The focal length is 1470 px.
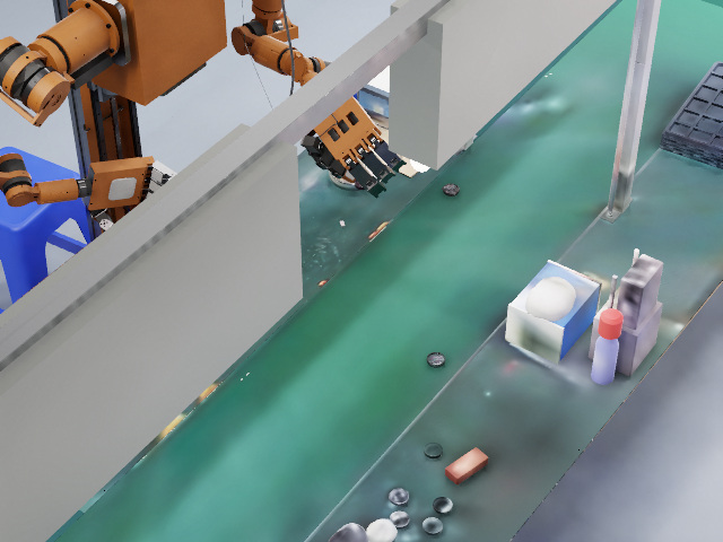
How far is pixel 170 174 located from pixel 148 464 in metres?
0.780

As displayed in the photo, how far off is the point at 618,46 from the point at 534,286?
3.686ft

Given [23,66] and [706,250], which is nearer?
[23,66]

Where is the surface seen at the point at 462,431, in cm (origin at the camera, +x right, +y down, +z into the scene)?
(20.3, 32.3, 296.0)

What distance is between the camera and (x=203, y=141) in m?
4.898

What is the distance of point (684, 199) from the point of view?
11.502ft

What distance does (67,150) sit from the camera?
15.953 feet

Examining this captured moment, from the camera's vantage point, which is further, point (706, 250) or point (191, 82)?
point (191, 82)

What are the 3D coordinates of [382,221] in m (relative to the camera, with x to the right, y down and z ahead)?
(0.049, -0.115, 3.445)

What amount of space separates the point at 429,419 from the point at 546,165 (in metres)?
0.892

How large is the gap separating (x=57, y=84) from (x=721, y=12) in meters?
2.008

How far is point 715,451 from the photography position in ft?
12.775

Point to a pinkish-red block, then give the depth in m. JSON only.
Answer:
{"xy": [469, 468], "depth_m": 2.861}

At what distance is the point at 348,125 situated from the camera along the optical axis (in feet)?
10.958

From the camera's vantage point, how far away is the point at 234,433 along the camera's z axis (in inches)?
116.53

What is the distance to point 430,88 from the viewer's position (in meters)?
1.692

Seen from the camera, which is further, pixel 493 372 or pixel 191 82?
pixel 191 82

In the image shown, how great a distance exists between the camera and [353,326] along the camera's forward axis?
3.186 m

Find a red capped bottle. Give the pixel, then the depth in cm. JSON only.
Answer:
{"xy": [608, 321], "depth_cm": 294.1}
